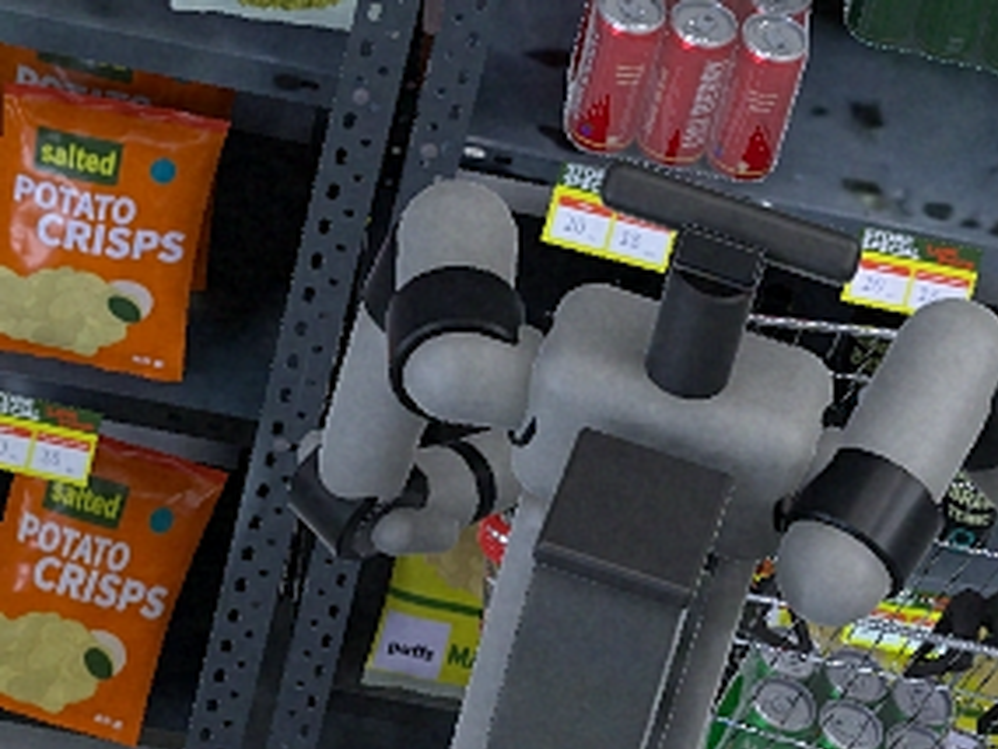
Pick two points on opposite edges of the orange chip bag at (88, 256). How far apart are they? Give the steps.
Real size ~ 23.2 cm
Opposite edges: (69, 360), (118, 98)
Size in pixels = sqrt((118 - 69)**2 + (360 - 98)**2) = 267 px
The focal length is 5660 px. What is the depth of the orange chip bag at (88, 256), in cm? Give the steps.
Depth = focal length * real size / size in pixels = 5660 * 23.2 / 267 = 491.8 cm
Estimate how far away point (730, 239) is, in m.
3.738
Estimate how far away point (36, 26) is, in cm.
447.2
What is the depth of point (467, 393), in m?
3.835
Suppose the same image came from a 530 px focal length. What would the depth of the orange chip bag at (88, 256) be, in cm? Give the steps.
Depth = focal length * real size / size in pixels = 530 * 23.2 / 267 = 46.1 cm
